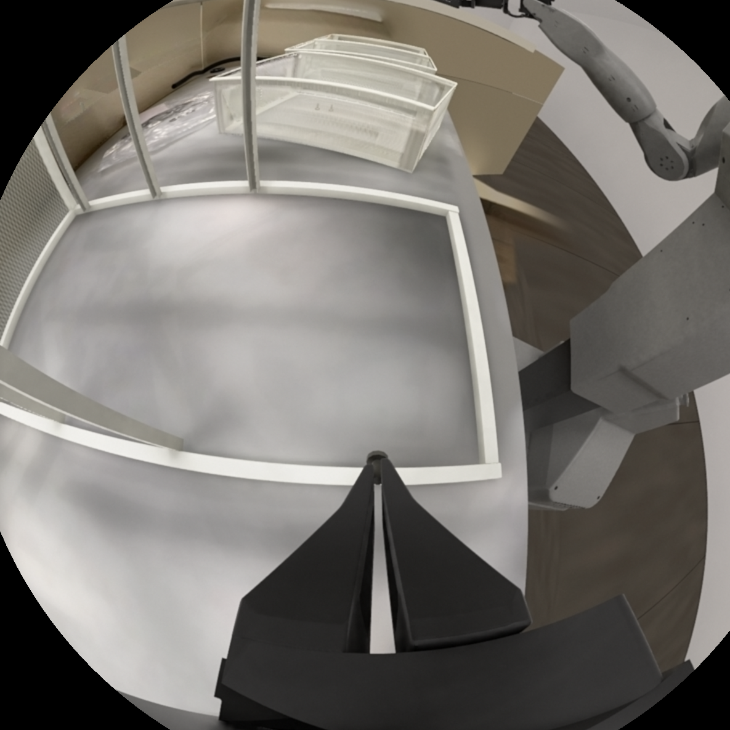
(1) From this vantage point, how far off is the mesh drawer at (388, 100)? Roughly is fine.
Solution: 24 cm
(2) Horizontal and vertical move so the jaws point at the mesh drawer at (388, 100)? Roughly is fine.
Solution: 1 cm to the right, 27 cm up
